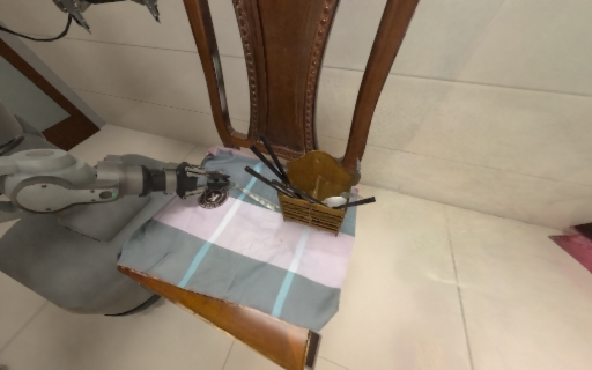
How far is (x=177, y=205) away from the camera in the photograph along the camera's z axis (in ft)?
1.603

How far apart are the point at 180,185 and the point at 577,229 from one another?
1.602m

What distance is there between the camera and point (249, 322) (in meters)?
0.338

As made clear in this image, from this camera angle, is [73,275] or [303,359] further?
[73,275]

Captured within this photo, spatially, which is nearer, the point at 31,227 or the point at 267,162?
the point at 267,162

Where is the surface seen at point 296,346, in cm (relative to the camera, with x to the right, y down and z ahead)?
(0.1, 29.0, 31.7)

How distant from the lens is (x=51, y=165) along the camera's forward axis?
0.267 meters

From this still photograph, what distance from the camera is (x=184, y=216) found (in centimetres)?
46.2

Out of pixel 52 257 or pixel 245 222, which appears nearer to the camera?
pixel 245 222

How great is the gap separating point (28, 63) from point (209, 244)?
1.772 m

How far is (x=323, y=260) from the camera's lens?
398 millimetres

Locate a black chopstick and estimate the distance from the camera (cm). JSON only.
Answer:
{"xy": [267, 146], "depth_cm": 29.5}

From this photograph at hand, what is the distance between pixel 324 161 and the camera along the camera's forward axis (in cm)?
33.1

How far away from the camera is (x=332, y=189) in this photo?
38.9 centimetres

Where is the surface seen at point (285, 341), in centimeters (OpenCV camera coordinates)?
(-2.0, 28.5, 32.1)

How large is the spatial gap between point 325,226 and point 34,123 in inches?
76.57

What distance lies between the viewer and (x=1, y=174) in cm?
24.0

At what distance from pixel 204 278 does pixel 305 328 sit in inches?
9.12
